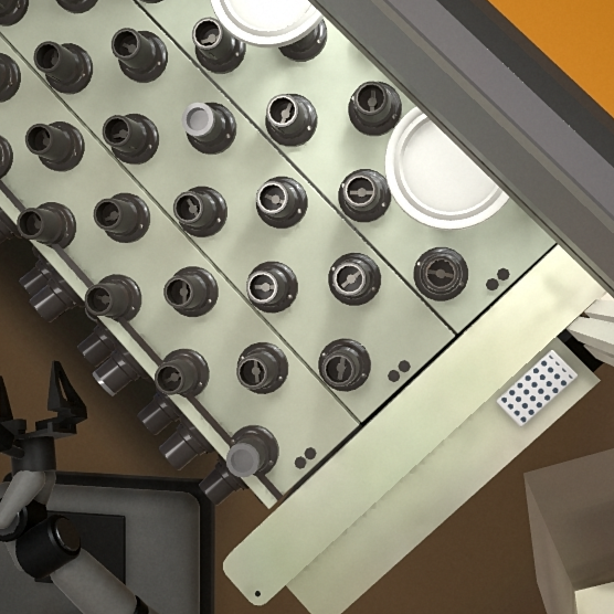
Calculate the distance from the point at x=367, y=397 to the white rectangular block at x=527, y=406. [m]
0.173 m

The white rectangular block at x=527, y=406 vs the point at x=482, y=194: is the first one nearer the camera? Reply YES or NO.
NO

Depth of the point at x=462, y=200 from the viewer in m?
0.629 m

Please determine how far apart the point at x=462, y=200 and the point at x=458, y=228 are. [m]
0.026 m

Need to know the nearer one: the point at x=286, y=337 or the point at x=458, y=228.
The point at x=458, y=228

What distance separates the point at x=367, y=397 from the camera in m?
0.795 m

